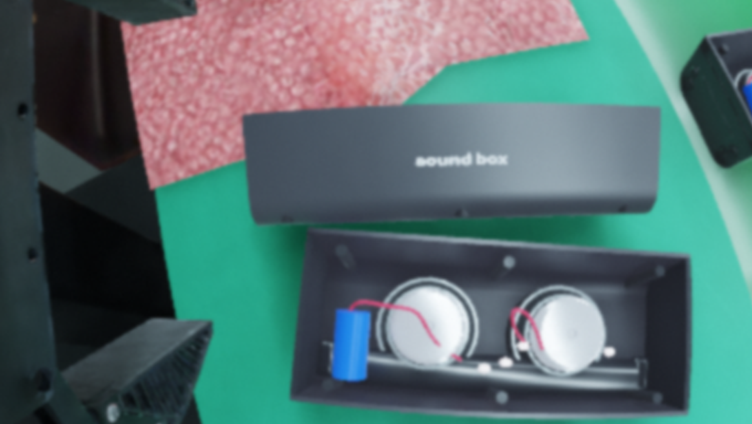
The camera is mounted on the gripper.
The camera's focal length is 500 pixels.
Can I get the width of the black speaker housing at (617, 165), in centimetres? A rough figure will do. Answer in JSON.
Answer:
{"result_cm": 6}
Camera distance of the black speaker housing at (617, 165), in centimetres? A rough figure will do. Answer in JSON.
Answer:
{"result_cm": 24}
